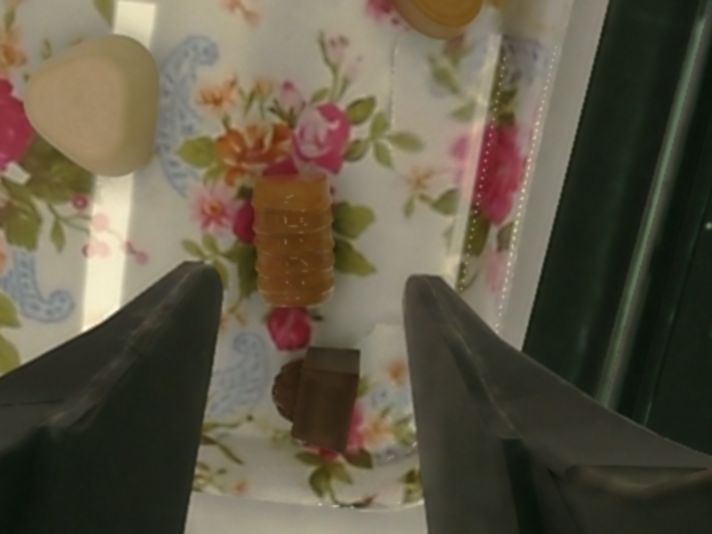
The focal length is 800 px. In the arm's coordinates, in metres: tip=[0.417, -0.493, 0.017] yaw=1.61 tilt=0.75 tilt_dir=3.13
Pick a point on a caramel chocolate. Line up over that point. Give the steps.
Caramel chocolate: at (306, 263)
Spot straight below the gripper: (308, 213)
Offset right in the picture: about 0.001 m
Offset up in the picture: about -0.012 m
Picture right, in the arm's axes = (cos(yaw), sin(yaw)) = (cos(1.61), sin(1.61)) = (-0.039, 0.999)
Picture up, in the arm's axes = (-sin(yaw), cos(yaw)) = (-0.999, -0.039)
Move = offset right * picture right + offset up * picture up = 0.001 * (-0.039, 0.999) + (-0.012) * (-0.999, -0.039) = (0.012, 0.001) m
New position = tip + move = (0.417, -0.493) + (0.012, 0.001) = (0.429, -0.492) m
Distance to move = sqrt(0.012^2 + 0.001^2) = 0.012 m
Already lined up (within 0.02 m)? 0.012 < 0.02, so yes
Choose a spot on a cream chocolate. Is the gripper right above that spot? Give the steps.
Cream chocolate: at (85, 109)
Spot straight below the gripper: (308, 213)
Offset right in the picture: about -0.050 m
Offset up in the picture: about 0.023 m
Picture right, in the arm's axes = (cos(yaw), sin(yaw)) = (cos(1.61), sin(1.61)) = (-0.039, 0.999)
Picture up, in the arm's axes = (-sin(yaw), cos(yaw)) = (-0.999, -0.039)
Move = offset right * picture right + offset up * picture up = -0.050 * (-0.039, 0.999) + 0.023 * (-0.999, -0.039) = (-0.021, -0.051) m
New position = tip + move = (0.417, -0.493) + (-0.021, -0.051) = (0.396, -0.544) m
Distance to move = sqrt((-0.021)^2 + (-0.051)^2) = 0.055 m
Lined up (within 0.02 m)? 0.055 >= 0.02, so no
